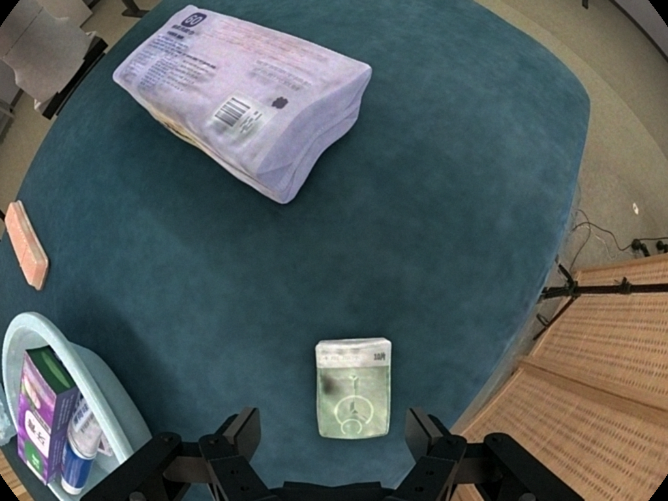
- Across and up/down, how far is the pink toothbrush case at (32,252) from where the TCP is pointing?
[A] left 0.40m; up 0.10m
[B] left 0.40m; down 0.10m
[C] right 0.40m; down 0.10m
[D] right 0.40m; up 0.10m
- A
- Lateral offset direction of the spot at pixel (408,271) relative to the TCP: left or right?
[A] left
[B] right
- B
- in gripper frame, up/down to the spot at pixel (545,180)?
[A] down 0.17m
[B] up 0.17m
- B
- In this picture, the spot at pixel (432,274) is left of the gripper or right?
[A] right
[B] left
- A
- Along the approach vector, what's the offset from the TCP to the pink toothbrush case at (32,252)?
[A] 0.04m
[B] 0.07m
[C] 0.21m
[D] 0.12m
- B
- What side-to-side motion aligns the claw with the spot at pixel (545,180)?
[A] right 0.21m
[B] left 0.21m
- A
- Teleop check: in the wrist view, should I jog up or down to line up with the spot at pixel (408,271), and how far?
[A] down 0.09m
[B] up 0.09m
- B
